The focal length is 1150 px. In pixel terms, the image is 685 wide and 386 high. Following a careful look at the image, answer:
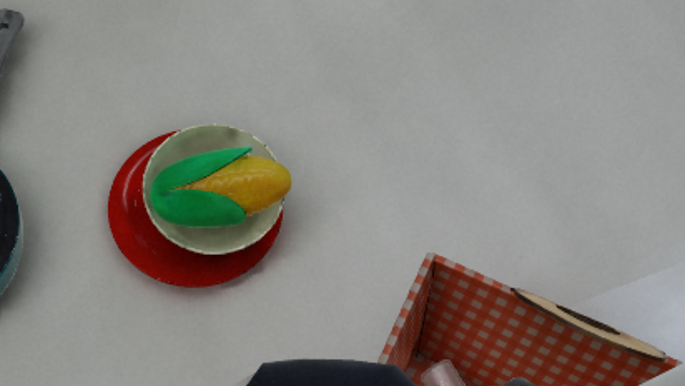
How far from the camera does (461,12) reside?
77.0 centimetres

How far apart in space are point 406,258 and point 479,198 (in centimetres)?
6.3

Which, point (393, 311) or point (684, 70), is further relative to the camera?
point (684, 70)

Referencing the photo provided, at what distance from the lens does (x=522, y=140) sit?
73.3 centimetres

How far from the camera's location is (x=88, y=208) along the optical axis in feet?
2.245

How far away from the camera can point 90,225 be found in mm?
680

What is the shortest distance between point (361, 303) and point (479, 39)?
20.5 centimetres

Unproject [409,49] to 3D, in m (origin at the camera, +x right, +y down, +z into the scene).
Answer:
(0.044, -0.095, 0.754)

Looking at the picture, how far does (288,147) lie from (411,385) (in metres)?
0.445

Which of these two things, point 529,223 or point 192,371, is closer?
point 192,371

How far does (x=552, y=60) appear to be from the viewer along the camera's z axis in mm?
761

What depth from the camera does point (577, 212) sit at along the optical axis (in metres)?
0.715

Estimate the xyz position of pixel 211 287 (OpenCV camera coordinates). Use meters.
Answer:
(-0.076, 0.055, 0.671)

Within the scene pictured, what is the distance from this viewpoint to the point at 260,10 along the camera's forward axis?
2.476 ft

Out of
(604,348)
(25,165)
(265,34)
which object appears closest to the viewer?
(604,348)

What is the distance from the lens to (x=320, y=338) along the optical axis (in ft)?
2.179

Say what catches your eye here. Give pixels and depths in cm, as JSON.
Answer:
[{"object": "toy corn cob", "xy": [185, 182], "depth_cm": 63.5}]

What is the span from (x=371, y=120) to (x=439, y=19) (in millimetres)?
93
